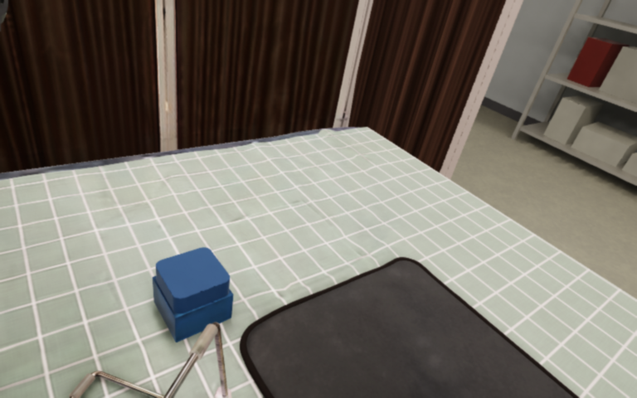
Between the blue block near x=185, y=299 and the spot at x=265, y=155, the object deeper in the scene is the spot at x=265, y=155.
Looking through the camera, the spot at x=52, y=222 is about 0.527m away.
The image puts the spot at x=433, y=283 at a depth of 0.548m.
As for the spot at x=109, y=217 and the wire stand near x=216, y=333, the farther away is the spot at x=109, y=217.
